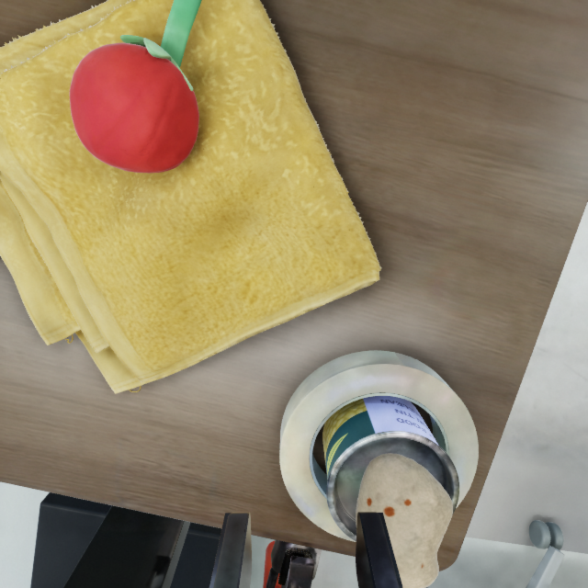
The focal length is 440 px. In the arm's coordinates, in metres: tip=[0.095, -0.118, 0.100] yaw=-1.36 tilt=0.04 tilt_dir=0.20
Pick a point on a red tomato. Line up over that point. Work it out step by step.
Red tomato: at (142, 120)
Going straight down, the gripper lands at: (298, 374)
Gap right in the picture ≈ -0.062 m
Gap up in the picture ≈ 0.133 m
Picture right, in the arm's axes = (cos(yaw), sin(yaw)) = (cos(-1.36), sin(-1.36)) = (0.209, -0.978)
Picture up, in the arm's axes = (-sin(yaw), cos(yaw)) = (0.978, 0.209)
Move = gap right × picture right + gap up × picture up = -0.062 × (0.209, -0.978) + 0.133 × (0.978, 0.209) = (0.117, 0.088) m
Target = tip + move = (0.095, -0.118) + (0.117, 0.088) = (0.212, -0.030) m
Length of the move = √(0.117² + 0.088²) = 0.146 m
Lined up before moving (within 0.02 m)? 0.146 ≥ 0.02, so no
